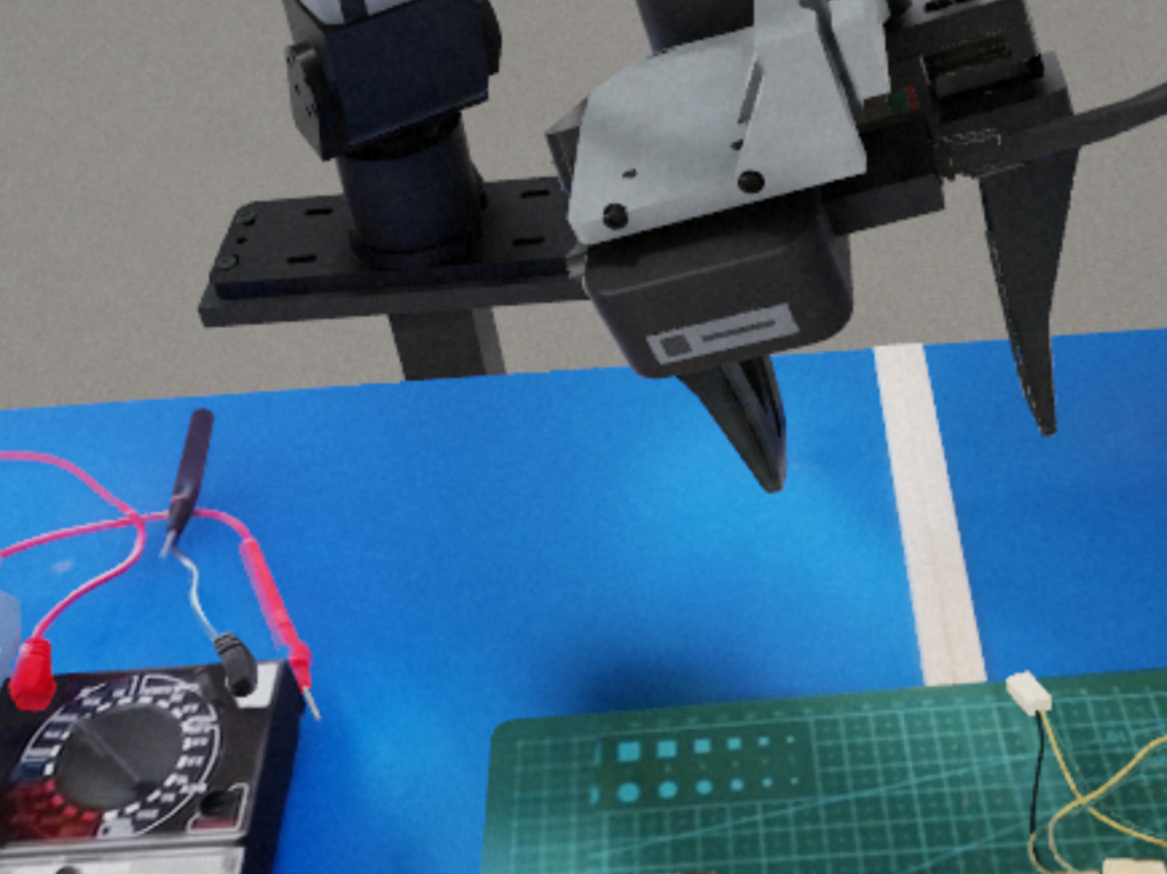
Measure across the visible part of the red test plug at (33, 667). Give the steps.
Real size: about 2.4 cm
Endpoints: (33, 638), (33, 709)
Size in pixels = 709 - 638 = 71 px
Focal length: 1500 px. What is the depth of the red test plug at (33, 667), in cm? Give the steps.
Depth = focal length * real size / size in pixels = 1500 * 2.4 / 71 = 50.7 cm
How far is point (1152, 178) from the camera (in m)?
1.940
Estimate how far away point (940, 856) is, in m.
0.454
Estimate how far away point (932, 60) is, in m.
0.299
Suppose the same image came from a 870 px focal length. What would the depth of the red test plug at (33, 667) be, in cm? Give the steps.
Depth = focal length * real size / size in pixels = 870 * 2.4 / 71 = 29.4 cm
